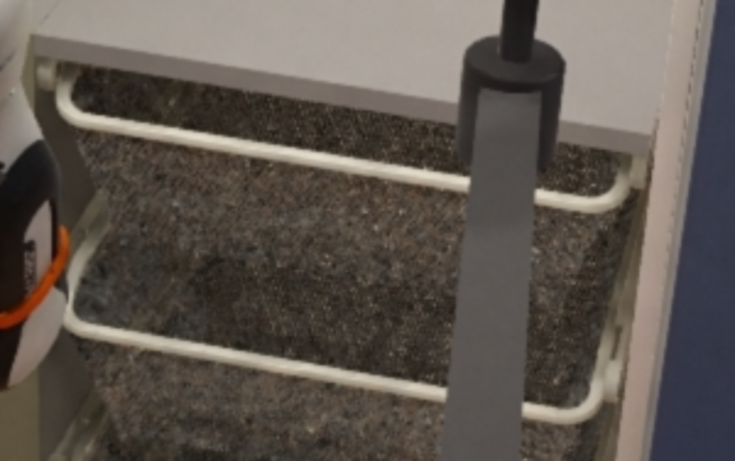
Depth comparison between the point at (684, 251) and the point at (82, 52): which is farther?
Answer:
point at (82, 52)
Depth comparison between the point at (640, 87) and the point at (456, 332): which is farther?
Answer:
point at (640, 87)
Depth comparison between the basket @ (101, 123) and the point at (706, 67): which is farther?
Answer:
basket @ (101, 123)
